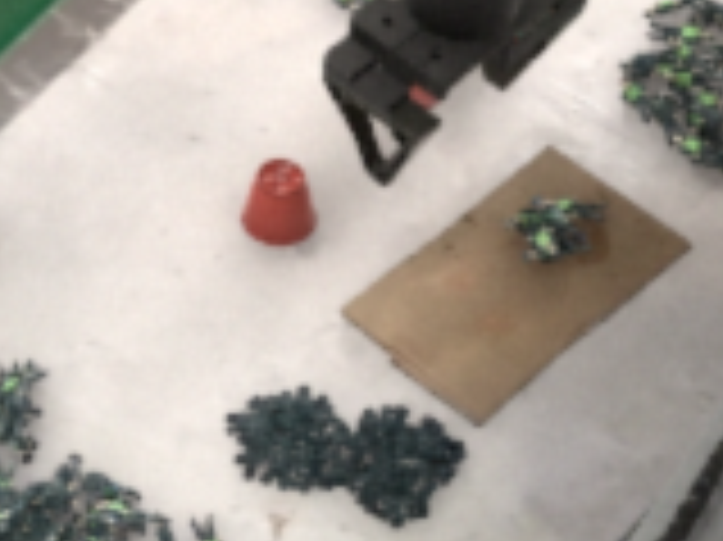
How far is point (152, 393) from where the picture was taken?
roughly 3.16 m
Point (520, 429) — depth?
roughly 3.15 m
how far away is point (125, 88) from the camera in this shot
roughly 3.30 m
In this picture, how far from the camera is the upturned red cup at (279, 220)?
roughly 3.22 m
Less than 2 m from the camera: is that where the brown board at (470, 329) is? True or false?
false
